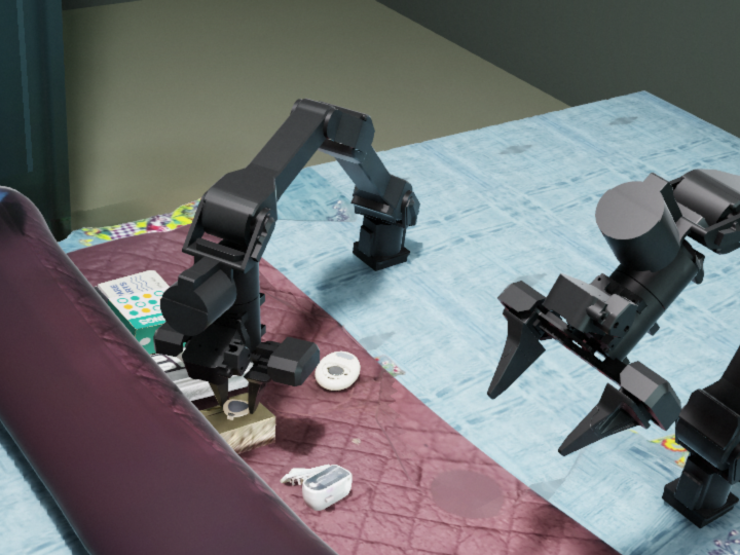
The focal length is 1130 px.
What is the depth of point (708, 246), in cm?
96.0
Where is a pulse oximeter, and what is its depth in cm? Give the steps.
Pixel: (331, 487)
Edges: (304, 500), (351, 472)
Span in the image = √((351 − 304)² + (500 − 472)²) = 55 px
Physical span ≈ 6.2 cm
Distance from the camera = focal length × physical span / span in the image = 1130 × 6.2 / 55 = 127.4 cm
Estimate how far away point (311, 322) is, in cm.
157.2
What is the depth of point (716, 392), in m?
1.244
